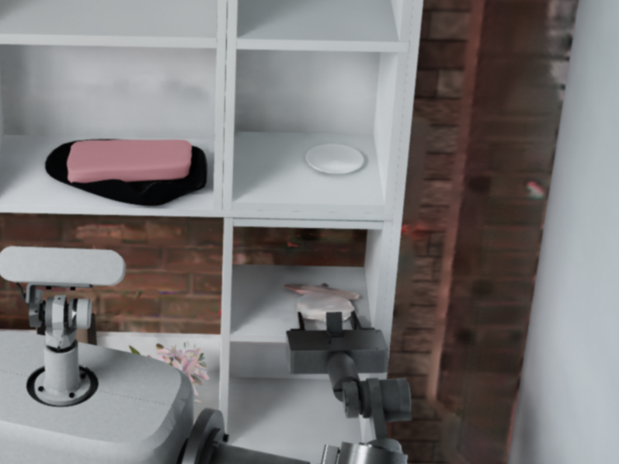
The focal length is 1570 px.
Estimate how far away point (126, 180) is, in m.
2.688
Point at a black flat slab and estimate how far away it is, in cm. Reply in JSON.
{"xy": [179, 186], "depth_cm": 263.9}
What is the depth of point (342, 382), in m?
2.523
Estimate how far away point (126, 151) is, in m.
2.721
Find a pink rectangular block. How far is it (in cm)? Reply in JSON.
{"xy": [134, 161], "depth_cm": 269.1}
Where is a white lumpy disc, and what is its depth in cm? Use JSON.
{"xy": [316, 302], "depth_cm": 283.5}
